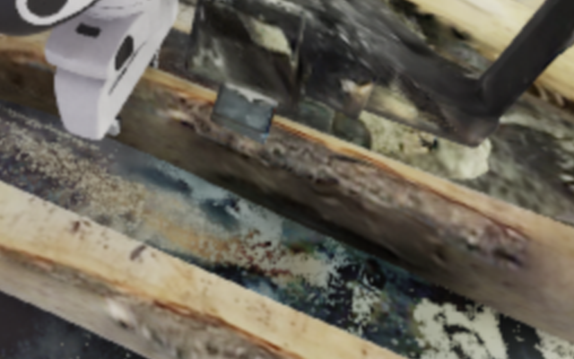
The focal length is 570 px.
Report the depth value at the pale wooden plank seen at x=507, y=263. Use a full sentence.
Answer: The pale wooden plank seen at x=507, y=263 lies at roughly 611 mm from the camera.
Distance from point x=123, y=321 to the pale wooden plank seen at x=507, y=263? Use a full sentence.
Answer: The estimated distance from point x=123, y=321 to the pale wooden plank seen at x=507, y=263 is 373 mm.
Report the depth value at point x=342, y=324. Use a full sentence.
Answer: Point x=342, y=324 sits 621 mm from the camera.
Range to point x=5, y=73? Use a full sentence.
Answer: Seen from the camera, point x=5, y=73 lies at a depth of 578 mm.
Looking at this photo, what's the depth of point x=209, y=75? Use a full sentence.
Answer: The estimated depth of point x=209, y=75 from the camera is 533 mm.
Say which is more distant from the camera: point x=568, y=77 or point x=351, y=190. Use a full sentence.
Answer: As for point x=568, y=77 and point x=351, y=190, the farther away is point x=568, y=77.
